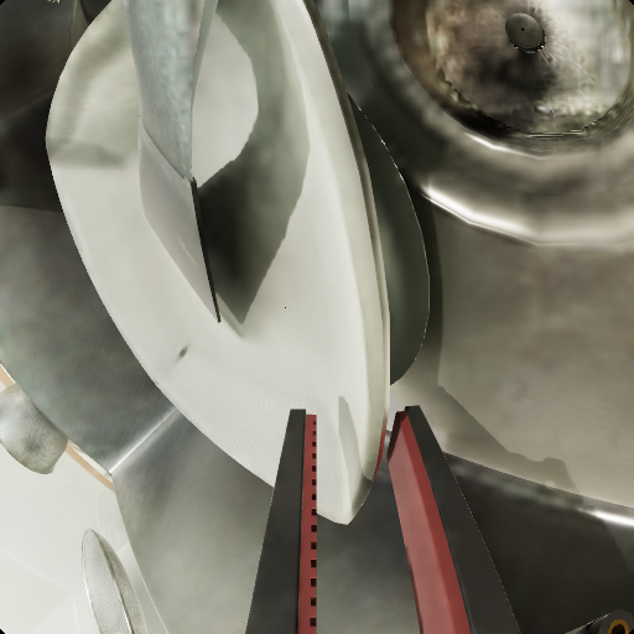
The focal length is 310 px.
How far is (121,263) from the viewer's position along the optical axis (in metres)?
0.173

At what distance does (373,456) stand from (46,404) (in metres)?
0.354

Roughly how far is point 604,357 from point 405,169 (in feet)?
0.274

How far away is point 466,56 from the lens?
62 mm

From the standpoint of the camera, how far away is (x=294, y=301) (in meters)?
0.112

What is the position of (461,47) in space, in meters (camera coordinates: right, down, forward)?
(0.044, -0.083, 0.061)

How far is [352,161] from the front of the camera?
3.5cm

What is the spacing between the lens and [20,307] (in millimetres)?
209

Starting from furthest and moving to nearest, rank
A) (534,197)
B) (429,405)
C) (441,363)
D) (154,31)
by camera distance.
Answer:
1. (429,405)
2. (441,363)
3. (534,197)
4. (154,31)

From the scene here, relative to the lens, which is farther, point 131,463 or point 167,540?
point 131,463

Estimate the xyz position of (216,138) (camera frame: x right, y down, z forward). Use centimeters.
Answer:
(-3.4, -6.1, 8.8)

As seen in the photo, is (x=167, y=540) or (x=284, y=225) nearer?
(x=284, y=225)

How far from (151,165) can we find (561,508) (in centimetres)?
23.1

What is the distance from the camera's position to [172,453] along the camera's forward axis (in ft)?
0.901

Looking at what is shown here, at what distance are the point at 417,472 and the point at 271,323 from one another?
0.085 metres

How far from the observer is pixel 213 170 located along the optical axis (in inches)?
3.90

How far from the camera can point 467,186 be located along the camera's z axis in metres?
0.072

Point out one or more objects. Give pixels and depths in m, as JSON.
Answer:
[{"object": "kitchen utensil", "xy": [176, 73], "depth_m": 0.034}]
